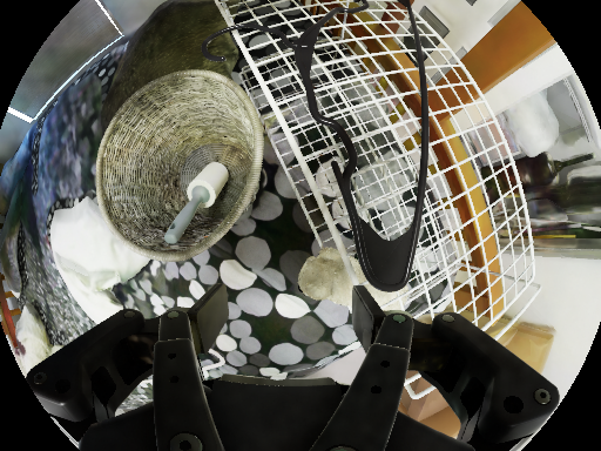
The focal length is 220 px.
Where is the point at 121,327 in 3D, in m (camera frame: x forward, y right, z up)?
(0.052, -0.063, -0.036)

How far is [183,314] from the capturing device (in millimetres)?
70

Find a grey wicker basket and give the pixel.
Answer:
(221,109)

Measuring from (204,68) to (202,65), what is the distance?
1.5 cm

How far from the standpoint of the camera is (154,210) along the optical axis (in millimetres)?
363

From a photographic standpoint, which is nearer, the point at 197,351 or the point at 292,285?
the point at 197,351

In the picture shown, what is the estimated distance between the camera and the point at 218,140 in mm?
456

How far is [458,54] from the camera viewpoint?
702 mm

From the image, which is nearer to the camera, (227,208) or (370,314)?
(370,314)

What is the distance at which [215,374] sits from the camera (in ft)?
1.55

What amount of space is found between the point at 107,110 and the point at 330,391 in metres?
0.75

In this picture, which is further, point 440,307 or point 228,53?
point 440,307

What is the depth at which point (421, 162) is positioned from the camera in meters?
0.15

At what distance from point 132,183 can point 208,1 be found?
630 millimetres

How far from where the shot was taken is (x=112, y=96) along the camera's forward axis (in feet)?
1.23

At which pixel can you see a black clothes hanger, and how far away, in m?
(391, 258), 0.156 m

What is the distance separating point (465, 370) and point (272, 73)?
2.354 feet

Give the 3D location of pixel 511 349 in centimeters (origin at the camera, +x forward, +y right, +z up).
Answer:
(73.7, 133.1, -78.2)

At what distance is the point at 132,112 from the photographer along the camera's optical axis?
246 millimetres
